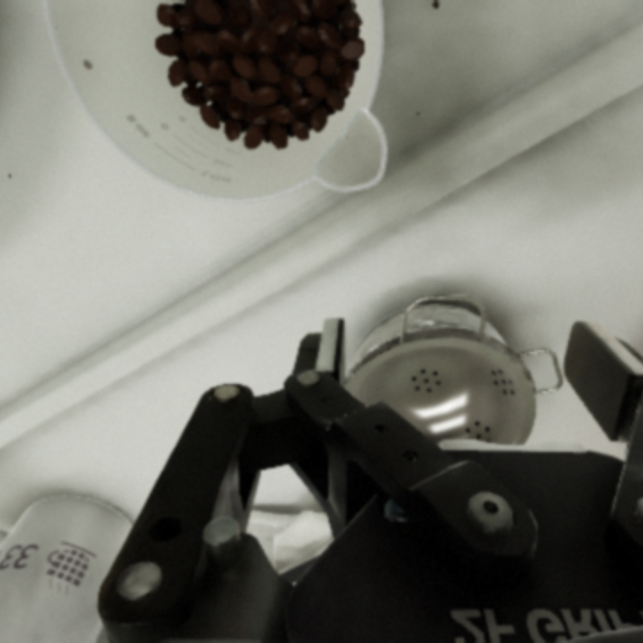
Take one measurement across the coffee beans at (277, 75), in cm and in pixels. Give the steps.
Real size ~ 6.5 cm
Edges: (167, 75), (355, 75)
Size in pixels = 355 - 167 = 188 px
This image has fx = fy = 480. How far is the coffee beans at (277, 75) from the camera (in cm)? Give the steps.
Depth = focal length * real size / size in pixels = 480 * 6.5 / 188 = 16.6 cm
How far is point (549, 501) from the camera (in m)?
0.085
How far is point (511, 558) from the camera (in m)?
0.065
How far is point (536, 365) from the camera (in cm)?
27.2
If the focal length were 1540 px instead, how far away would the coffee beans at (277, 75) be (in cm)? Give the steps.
Depth = focal length * real size / size in pixels = 1540 * 6.5 / 188 = 53.2 cm
